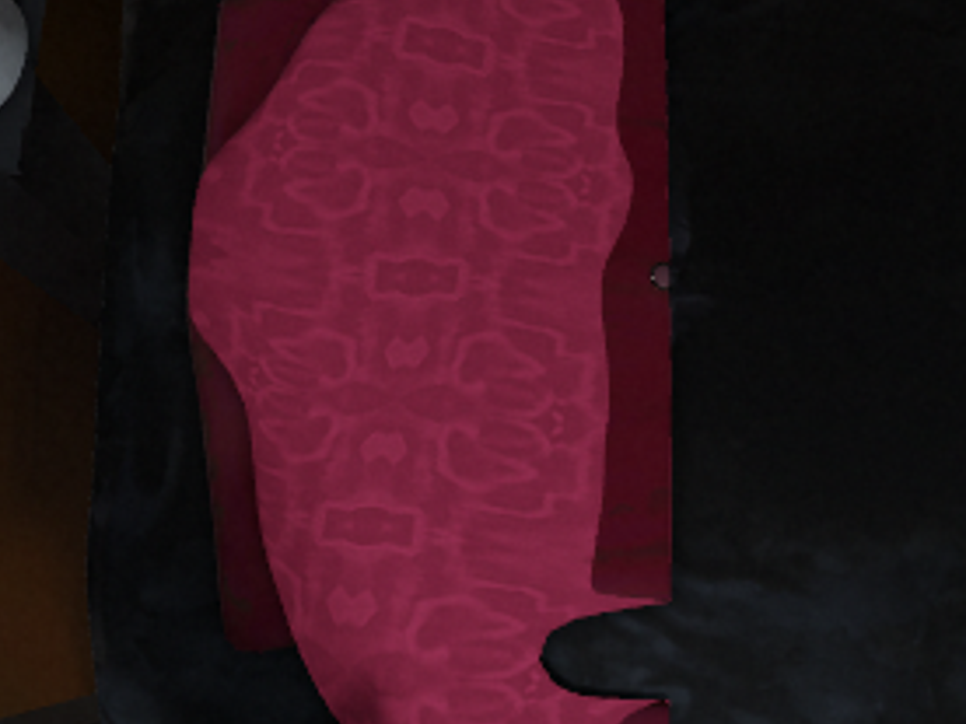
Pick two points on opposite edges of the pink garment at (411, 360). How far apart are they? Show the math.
Actual span ≈ 33.3 cm
Edge pixels: (193, 364), (668, 357)
Span in pixels = √((668 - 193)² + (364 - 357)²) = 475 px
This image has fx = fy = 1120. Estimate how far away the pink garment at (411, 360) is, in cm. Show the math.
Depth = focal length × actual span / span in pixels = 1120 × 33.3 / 475 = 78.5 cm
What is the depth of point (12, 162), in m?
0.770
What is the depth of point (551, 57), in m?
0.814
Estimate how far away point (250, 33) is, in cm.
80.3
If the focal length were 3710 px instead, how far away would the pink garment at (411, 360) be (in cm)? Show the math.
Depth = focal length × actual span / span in pixels = 3710 × 33.3 / 475 = 260.1 cm
